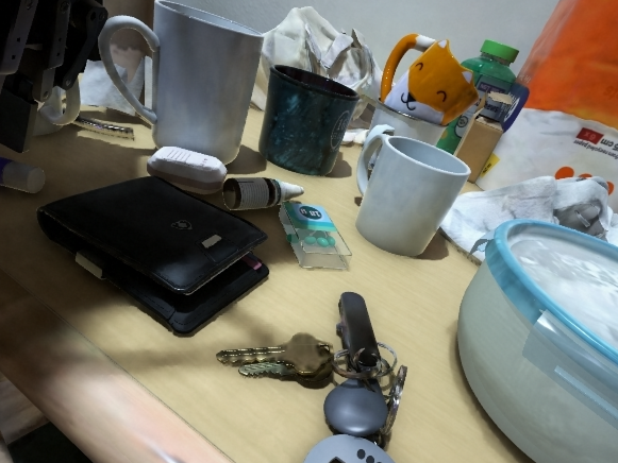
(1) Tell me the distance from the viewpoint to the small white mug seen at (422, 189). Tell me briefly.
Solution: 28.3 centimeters from the camera.
(2) Could you estimate how far the large white mug seen at (215, 90) is from the camera? Tell me briefly.
Solution: Close to 31.0 centimeters.
(3) If I drew a straight line from the orange mug seen at (417, 97) to the small white mug seen at (422, 189), how long would it be? Tell me briefly.
Solution: Somewhere around 18.0 centimeters.
(4) Give me the range from the camera to the black wallet seen at (159, 252). Tell me briefly.
Solution: It's roughly 19.2 centimeters from the lens.
